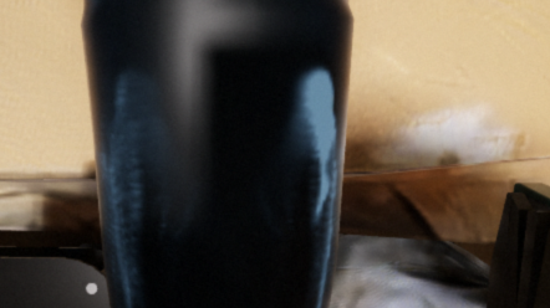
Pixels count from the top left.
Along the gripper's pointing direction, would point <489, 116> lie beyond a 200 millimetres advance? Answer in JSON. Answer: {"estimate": false}
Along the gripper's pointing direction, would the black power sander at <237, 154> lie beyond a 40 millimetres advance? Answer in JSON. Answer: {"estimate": false}
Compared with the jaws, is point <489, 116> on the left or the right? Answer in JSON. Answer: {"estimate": "right"}
